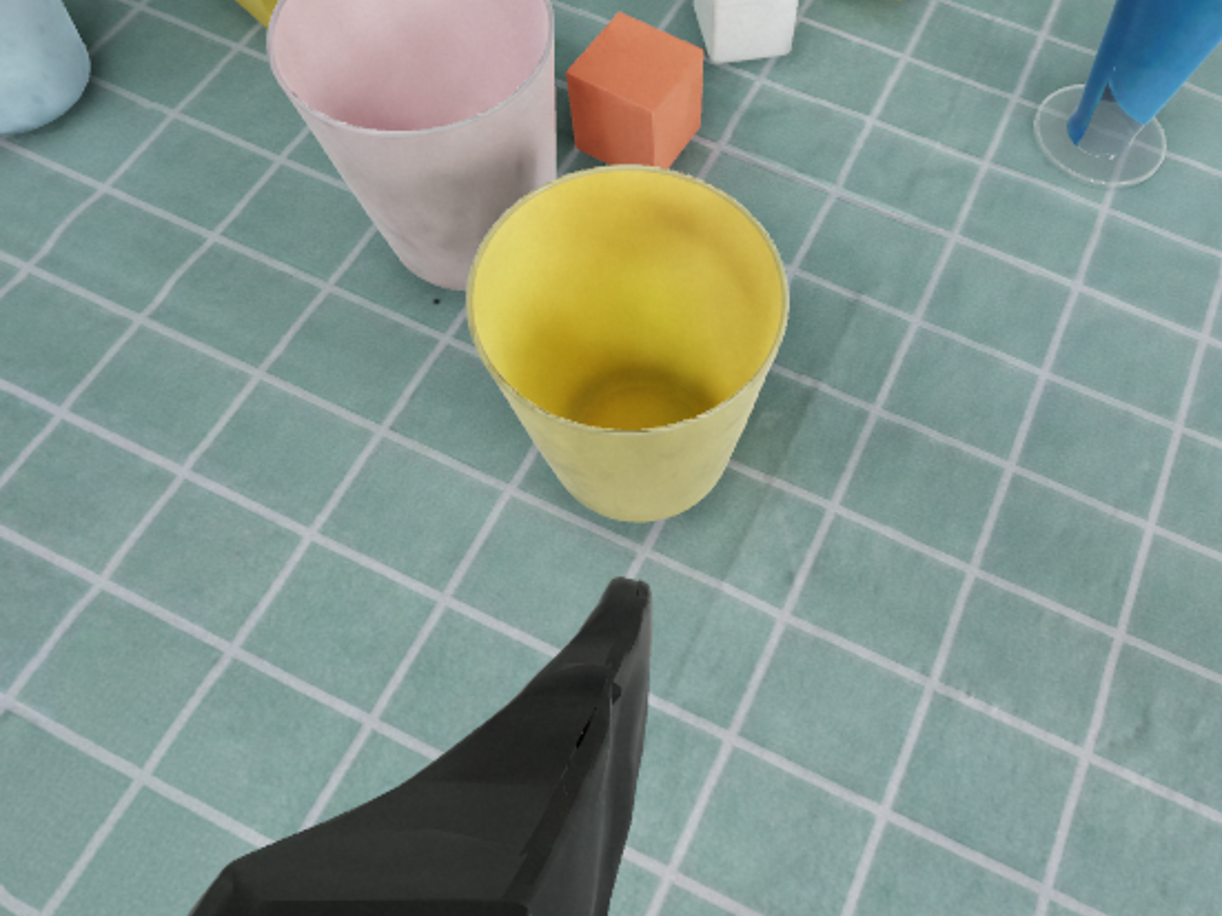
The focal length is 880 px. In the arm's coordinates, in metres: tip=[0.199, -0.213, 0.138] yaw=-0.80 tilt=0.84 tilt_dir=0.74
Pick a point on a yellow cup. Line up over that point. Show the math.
Yellow cup: at (646, 398)
Spot straight below the gripper: (845, 764)
Gap right in the picture ≈ -0.066 m
Gap up in the picture ≈ 0.111 m
Picture right, in the arm's axes = (cos(yaw), sin(yaw)) = (cos(-0.80), sin(-0.80)) = (0.697, -0.717)
Picture up, in the arm's axes = (-sin(yaw), cos(yaw)) = (0.717, 0.697)
Move = gap right · picture right + gap up · picture up = -0.066 · (0.697, -0.717) + 0.111 · (0.717, 0.697) = (0.034, 0.125) m
New position = tip + move = (0.199, -0.213) + (0.034, 0.125) = (0.233, -0.088) m
Length of the move = √(0.034² + 0.125²) = 0.130 m
Lined up already (within 0.02 m)? 0.130 ≥ 0.02, so no
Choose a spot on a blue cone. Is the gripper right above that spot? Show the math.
Blue cone: at (1169, 5)
Spot straight below the gripper: (845, 764)
Gap right in the picture ≈ 0.089 m
Gap up in the picture ≈ 0.225 m
Picture right, in the arm's axes = (cos(yaw), sin(yaw)) = (cos(-0.80), sin(-0.80)) = (0.697, -0.717)
Picture up, in the arm's axes = (-sin(yaw), cos(yaw)) = (0.717, 0.697)
Move = gap right · picture right + gap up · picture up = 0.089 · (0.697, -0.717) + 0.225 · (0.717, 0.697) = (0.223, 0.093) m
New position = tip + move = (0.199, -0.213) + (0.223, 0.093) = (0.422, -0.120) m
Length of the move = √(0.223² + 0.093²) = 0.242 m
Lined up (within 0.02 m)? 0.242 ≥ 0.02, so no
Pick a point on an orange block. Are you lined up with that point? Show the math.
Orange block: at (637, 78)
Spot straight below the gripper: (845, 764)
Gap right in the picture ≈ -0.077 m
Gap up in the picture ≈ 0.217 m
Picture right, in the arm's axes = (cos(yaw), sin(yaw)) = (cos(-0.80), sin(-0.80)) = (0.697, -0.717)
Picture up, in the arm's axes = (-sin(yaw), cos(yaw)) = (0.717, 0.697)
Move = gap right · picture right + gap up · picture up = -0.077 · (0.697, -0.717) + 0.217 · (0.717, 0.697) = (0.102, 0.206) m
New position = tip + move = (0.199, -0.213) + (0.102, 0.206) = (0.301, -0.007) m
Length of the move = √(0.102² + 0.206²) = 0.230 m
Lined up (within 0.02 m)? 0.230 ≥ 0.02, so no
